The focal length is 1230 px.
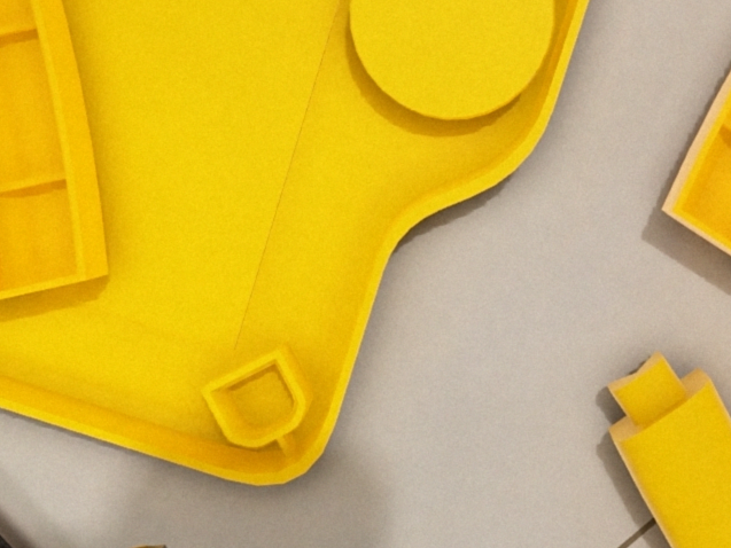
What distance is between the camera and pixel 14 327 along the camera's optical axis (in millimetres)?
230

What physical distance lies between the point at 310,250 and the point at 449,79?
4.0cm

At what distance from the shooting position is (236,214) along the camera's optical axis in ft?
0.732

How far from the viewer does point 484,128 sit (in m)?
0.218

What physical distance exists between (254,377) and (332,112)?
0.050 m

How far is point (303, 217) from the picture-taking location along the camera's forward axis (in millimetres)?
223

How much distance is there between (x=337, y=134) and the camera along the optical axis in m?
0.221

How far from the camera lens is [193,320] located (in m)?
0.225

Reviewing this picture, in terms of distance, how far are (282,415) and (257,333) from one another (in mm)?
16

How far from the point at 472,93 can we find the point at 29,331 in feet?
0.300

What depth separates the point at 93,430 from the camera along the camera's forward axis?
218mm

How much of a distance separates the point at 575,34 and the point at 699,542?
0.089m

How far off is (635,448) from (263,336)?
2.74 inches

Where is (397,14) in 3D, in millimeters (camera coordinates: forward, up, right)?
(208, 43, 5)

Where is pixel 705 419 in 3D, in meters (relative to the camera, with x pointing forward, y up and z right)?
(0.205, -0.025, 0.058)

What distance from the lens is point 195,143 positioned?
8.77 inches

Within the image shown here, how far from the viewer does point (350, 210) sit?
222mm

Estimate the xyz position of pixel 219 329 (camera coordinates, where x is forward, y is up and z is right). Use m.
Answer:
(0.225, -0.010, -0.026)
